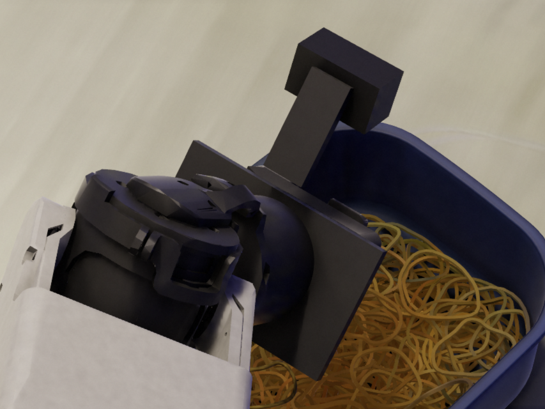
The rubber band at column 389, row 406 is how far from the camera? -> 934 mm.
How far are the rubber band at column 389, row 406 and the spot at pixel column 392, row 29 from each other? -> 264 mm.
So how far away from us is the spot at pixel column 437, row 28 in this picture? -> 1110 mm.
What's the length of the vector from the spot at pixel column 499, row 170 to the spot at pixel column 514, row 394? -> 150 mm.
